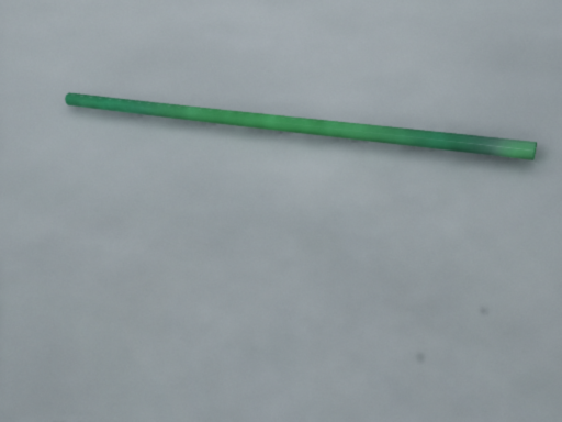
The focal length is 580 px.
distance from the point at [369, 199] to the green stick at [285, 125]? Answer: Estimated: 6cm.
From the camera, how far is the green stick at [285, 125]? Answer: The green stick at [285, 125] sits about 28cm away.
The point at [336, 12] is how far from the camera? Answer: Close to 35cm.
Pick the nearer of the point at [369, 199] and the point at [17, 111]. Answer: Should be the point at [369, 199].
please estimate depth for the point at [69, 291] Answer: It's roughly 25cm from the lens.
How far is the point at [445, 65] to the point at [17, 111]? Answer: The distance is about 26cm.
